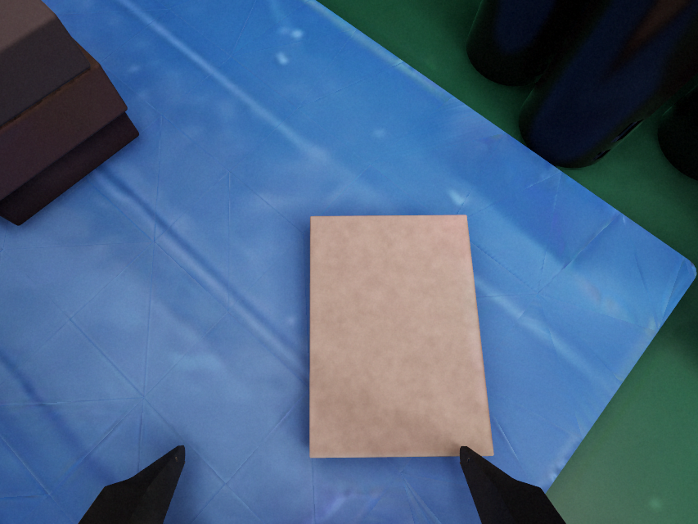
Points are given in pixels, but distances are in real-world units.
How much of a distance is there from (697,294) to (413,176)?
142 millimetres

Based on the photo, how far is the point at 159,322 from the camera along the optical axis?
0.196 meters

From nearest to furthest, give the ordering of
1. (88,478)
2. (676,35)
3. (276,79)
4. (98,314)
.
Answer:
1. (676,35)
2. (88,478)
3. (98,314)
4. (276,79)

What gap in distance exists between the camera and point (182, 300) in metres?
0.200

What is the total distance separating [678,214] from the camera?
228 millimetres

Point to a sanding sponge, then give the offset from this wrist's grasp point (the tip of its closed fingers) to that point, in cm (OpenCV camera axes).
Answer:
[407,382], offset (3.2, -2.2, 0.2)

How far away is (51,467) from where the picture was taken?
17.6 centimetres

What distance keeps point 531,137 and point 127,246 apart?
0.205 meters

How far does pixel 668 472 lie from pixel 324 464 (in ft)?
0.466

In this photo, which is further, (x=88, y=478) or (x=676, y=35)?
(x=88, y=478)

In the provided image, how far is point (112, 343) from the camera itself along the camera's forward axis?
19.2 cm

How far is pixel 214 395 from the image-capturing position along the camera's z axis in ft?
0.617

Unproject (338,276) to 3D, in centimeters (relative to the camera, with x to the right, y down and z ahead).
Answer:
(-0.5, 0.6, 18.2)

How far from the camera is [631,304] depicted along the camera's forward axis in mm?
210

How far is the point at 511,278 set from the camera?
0.211 meters

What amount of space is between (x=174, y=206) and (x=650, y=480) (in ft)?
0.786

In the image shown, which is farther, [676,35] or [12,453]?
[12,453]

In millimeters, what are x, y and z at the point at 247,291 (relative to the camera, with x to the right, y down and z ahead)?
(-47, 13, 203)
